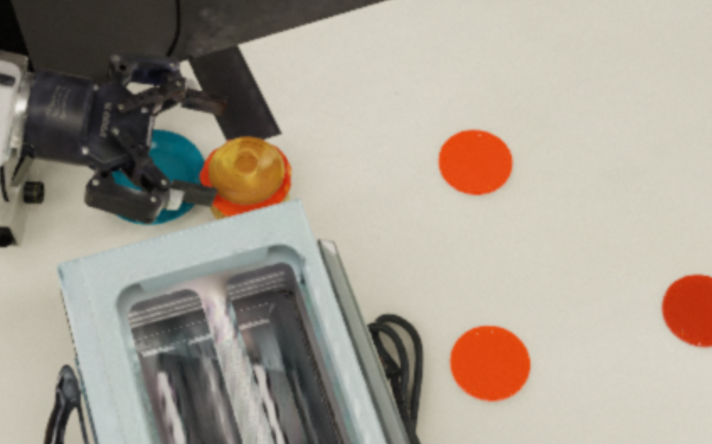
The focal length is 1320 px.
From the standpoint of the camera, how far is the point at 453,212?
1.175 metres

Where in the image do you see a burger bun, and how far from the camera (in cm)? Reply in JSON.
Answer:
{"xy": [261, 174], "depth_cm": 111.4}

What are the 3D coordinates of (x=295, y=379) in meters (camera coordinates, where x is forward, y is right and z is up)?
(0.976, -0.045, -0.117)

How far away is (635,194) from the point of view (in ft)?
3.898

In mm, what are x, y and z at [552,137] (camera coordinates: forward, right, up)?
(1216, 181, 78)

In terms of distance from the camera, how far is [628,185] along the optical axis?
1.192 metres

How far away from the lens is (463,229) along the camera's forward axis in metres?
1.167

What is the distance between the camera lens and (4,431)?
3.500 ft

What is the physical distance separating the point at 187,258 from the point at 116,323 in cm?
6.8

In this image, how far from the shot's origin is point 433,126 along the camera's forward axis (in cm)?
121.9

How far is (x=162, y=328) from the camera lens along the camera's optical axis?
39.03 inches

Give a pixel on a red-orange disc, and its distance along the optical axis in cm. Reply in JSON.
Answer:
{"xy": [704, 310], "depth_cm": 112.7}

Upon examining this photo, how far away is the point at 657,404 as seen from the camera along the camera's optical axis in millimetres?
1090
